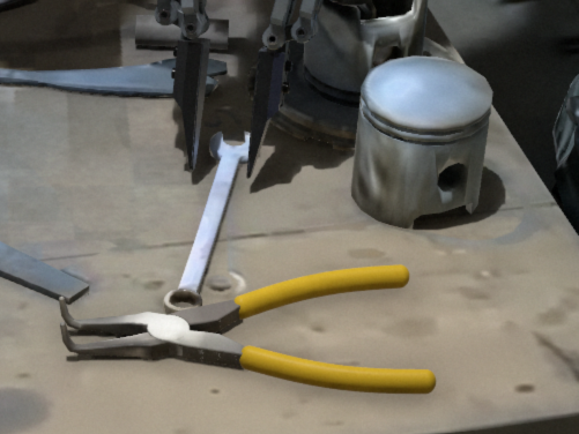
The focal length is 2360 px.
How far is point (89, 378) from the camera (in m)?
0.970
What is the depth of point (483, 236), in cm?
106.3
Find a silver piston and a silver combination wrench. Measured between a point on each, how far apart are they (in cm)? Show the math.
Silver piston: pixel (402, 106), depth ≈ 103.9 cm
Silver combination wrench: pixel (195, 257), depth ≈ 103.2 cm
Offset in the image plane ≈ 11.3 cm
Depth offset = 103.9 − 103.2 = 0.7 cm
Total distance = √(offset in the image plane² + depth offset²) = √(11.3² + 0.7²) = 11.3 cm
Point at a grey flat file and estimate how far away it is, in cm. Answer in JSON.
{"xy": [27, 267], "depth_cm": 102.4}
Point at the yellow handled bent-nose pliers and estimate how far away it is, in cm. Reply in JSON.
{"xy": [201, 321], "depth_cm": 98.9}
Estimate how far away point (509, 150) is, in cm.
112.1
